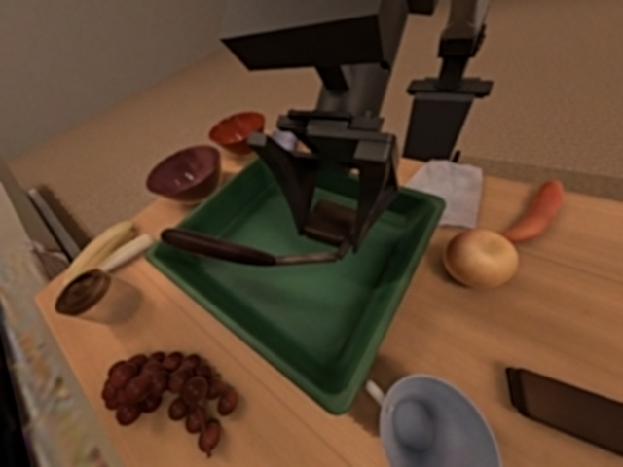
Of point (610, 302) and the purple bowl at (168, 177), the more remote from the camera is the purple bowl at (168, 177).
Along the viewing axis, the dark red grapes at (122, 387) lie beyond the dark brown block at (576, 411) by 5.2 cm.
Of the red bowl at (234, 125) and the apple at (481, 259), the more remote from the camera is the red bowl.
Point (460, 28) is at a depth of 42.6 cm.
